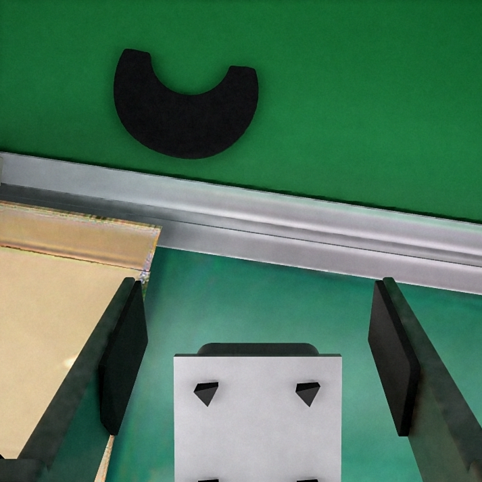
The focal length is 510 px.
<question>For the fingers to point straight at the point at [36, 419], how much horizontal and vertical travel is needed?</question>
<answer>Left: 12.3 cm, down: 9.8 cm</answer>
<question>Gripper-to-point at [151, 130] alignment offset, please.</question>
<answer>Left: 6.2 cm, up: 4.2 cm</answer>
<question>Estimate the gripper-frame move that brings the fingertips to the point at [351, 18].</question>
<answer>Right: 5.4 cm, up: 9.9 cm, forward: 15.8 cm</answer>
<question>How far in front of the end effector tip, along its axis, is the point at [151, 130]?</question>
<answer>12.5 cm</answer>
<question>Along the viewing direction, how far away is the point at [36, 419]?</question>
<answer>28.0 cm</answer>
